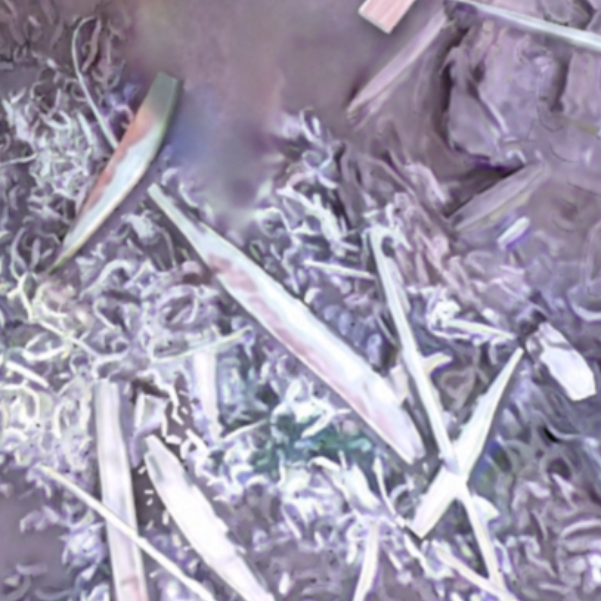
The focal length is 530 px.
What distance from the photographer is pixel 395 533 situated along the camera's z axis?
14.14 inches

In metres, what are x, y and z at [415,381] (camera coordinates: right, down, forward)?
(0.081, 0.057, 0.372)

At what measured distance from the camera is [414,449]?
0.365 meters

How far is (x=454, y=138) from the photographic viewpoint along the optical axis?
347 mm

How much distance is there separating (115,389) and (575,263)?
1.101ft

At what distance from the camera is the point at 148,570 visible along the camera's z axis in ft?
1.042

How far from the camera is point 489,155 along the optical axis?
344mm

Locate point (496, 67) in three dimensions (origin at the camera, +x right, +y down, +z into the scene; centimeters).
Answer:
(12.5, -14.8, 33.1)

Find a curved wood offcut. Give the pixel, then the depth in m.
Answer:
(154, 124), 0.376 m

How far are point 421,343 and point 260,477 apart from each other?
149 mm

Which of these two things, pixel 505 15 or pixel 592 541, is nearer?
pixel 505 15

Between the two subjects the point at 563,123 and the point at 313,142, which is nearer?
the point at 563,123

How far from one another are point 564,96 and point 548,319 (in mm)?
159

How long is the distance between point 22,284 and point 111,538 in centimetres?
18.5

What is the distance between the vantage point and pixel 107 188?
1.243 ft

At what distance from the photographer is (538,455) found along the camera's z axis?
14.92 inches

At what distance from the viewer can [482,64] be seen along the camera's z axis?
33.1cm

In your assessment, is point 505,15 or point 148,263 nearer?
point 505,15
